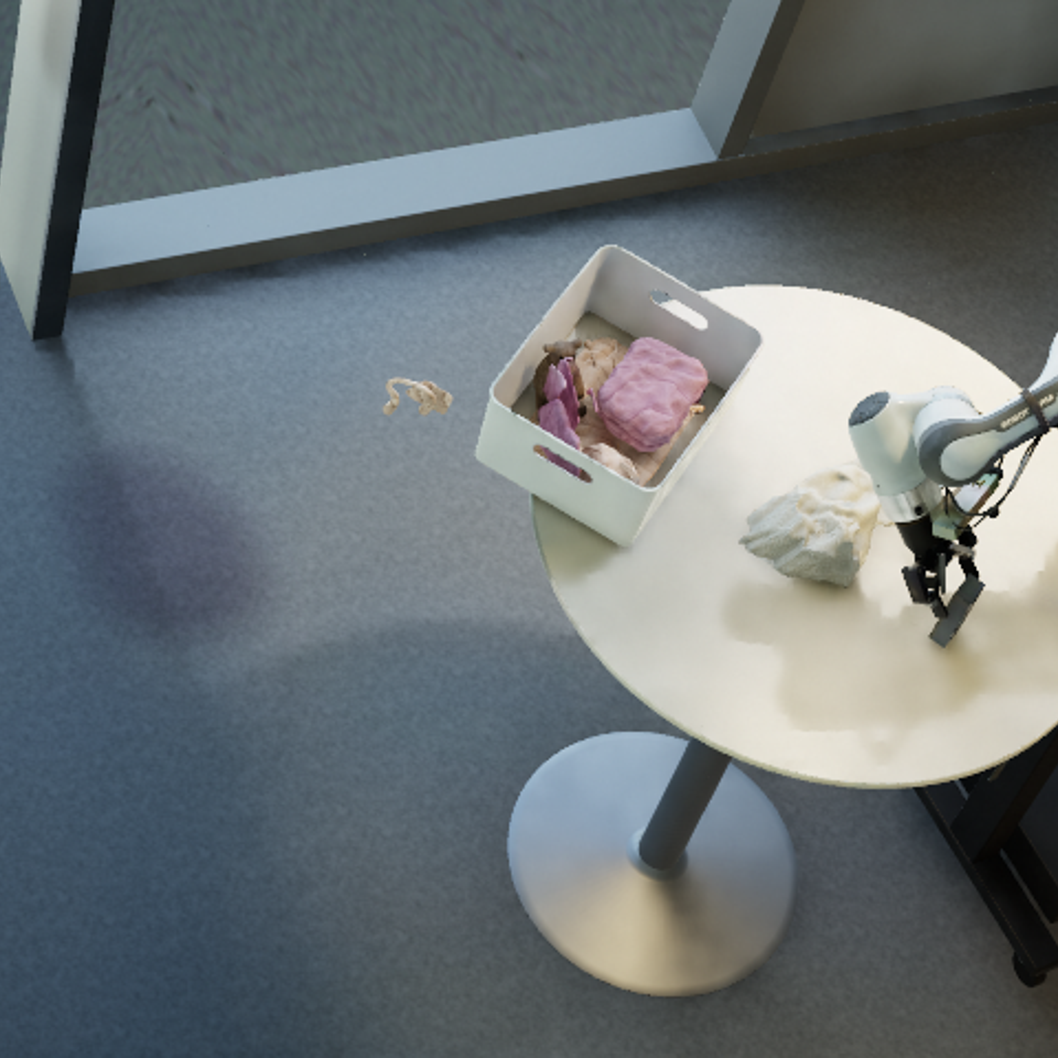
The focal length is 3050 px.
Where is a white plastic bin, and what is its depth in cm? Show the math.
Position in the image: (618, 294)
Edge pixels: (526, 339), (703, 445)
Size in pixels = √((703 − 526)² + (445 − 339)²) = 206 px
Real size ≈ 30.6 cm
Distance = focal length × real size / size in pixels = 3050 × 30.6 / 206 = 453.1 cm
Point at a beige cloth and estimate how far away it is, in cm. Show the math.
Position in the image: (816, 530)
Edge pixels: (791, 489), (849, 583)
Size in pixels = √((849 − 791)² + (583 − 489)²) = 110 px
Real size ≈ 17.5 cm
Distance = focal length × real size / size in pixels = 3050 × 17.5 / 110 = 485.2 cm
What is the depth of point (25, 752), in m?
5.407
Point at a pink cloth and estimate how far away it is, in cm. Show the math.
Position in the image: (653, 384)
Edge pixels: (619, 362), (682, 422)
Size in pixels = √((682 − 619)² + (422 − 362)²) = 87 px
Real size ≈ 13.4 cm
Distance = focal length × real size / size in pixels = 3050 × 13.4 / 87 = 469.8 cm
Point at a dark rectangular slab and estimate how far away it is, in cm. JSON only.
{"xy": [940, 635], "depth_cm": 452.1}
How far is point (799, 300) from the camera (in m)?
4.877
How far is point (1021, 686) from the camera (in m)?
4.524
